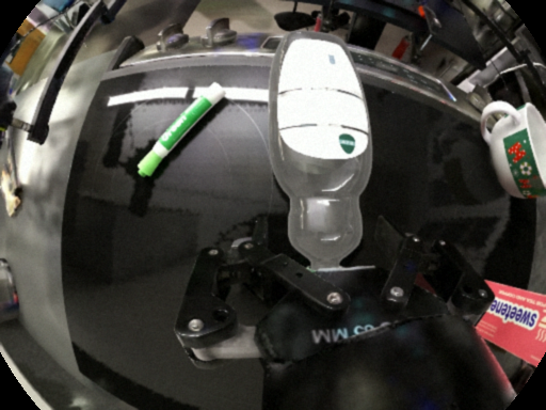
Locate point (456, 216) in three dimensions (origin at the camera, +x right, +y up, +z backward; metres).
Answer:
(0.215, -0.013, -0.184)

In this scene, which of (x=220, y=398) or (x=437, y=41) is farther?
(x=437, y=41)

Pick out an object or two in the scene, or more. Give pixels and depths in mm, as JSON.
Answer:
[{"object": "green marker", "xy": [205, 99], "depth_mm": 187}, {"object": "clear bottle", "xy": [315, 71], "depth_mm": 147}]

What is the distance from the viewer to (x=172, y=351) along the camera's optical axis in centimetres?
18.5

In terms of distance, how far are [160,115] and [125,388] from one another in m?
0.392

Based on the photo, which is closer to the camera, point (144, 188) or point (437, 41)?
point (144, 188)

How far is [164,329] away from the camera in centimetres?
18.8

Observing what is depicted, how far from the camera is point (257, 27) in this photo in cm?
123.0

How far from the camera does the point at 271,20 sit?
1.232m

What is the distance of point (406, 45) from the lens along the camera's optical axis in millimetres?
342

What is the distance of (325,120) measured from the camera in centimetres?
14.2

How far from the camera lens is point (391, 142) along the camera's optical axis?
19.4 cm

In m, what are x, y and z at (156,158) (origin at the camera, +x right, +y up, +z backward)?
(-0.116, 0.046, -0.188)

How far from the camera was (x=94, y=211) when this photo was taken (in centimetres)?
20.2

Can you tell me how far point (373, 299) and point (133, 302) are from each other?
0.801 ft

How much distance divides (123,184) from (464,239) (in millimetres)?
408

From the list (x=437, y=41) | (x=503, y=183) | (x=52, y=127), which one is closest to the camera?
(x=503, y=183)

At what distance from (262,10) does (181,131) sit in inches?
73.58
